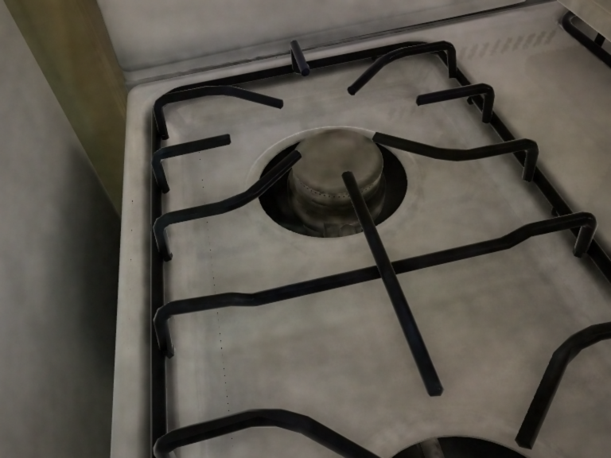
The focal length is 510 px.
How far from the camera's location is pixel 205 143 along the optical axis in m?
0.304

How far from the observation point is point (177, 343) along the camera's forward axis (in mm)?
260

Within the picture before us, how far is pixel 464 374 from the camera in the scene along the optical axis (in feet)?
0.813

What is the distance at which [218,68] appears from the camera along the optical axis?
0.414 m

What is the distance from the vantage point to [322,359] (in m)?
0.260

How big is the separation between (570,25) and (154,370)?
397mm

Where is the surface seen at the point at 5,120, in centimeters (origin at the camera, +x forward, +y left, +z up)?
(29.8, 17.7, 6.4)

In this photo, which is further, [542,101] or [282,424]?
[542,101]

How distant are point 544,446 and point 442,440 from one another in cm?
7.0

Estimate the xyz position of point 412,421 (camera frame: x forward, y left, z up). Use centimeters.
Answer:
(23.4, -4.9, -8.9)

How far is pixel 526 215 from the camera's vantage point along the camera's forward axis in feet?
0.988

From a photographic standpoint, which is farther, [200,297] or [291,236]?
[291,236]

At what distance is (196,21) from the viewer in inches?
15.46

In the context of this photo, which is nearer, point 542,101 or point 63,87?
point 542,101

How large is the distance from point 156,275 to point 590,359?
0.732 feet

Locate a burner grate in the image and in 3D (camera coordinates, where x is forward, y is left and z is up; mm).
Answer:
(418, 347), at (202, -45, -47)

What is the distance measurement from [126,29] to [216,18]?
6.9cm

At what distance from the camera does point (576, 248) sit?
0.259 m
